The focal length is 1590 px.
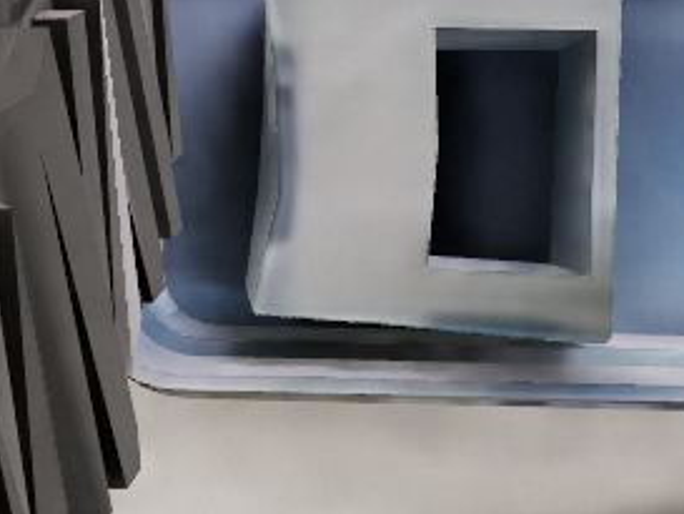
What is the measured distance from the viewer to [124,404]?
6.6 cm

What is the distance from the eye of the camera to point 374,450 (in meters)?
0.152

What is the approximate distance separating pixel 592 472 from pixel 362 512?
0.073 feet

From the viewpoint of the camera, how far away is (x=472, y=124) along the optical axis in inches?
4.73

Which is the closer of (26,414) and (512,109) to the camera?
(26,414)

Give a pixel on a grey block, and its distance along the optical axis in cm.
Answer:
(352,53), 10.4 cm

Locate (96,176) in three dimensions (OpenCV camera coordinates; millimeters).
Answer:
(-10, -3, 65)

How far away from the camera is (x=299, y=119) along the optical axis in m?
0.104

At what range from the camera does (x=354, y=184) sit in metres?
0.104

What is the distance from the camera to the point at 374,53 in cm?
10.3

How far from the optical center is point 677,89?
0.389ft

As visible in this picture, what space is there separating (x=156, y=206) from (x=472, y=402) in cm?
3.7

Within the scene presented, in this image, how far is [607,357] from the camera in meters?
0.111

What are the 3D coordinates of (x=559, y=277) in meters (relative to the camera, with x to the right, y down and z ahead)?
(0.014, 0.001, 0.103)

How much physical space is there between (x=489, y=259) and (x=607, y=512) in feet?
0.135

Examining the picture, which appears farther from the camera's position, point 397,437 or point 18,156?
point 397,437

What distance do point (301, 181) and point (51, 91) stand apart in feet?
0.155

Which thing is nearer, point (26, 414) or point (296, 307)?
point (26, 414)
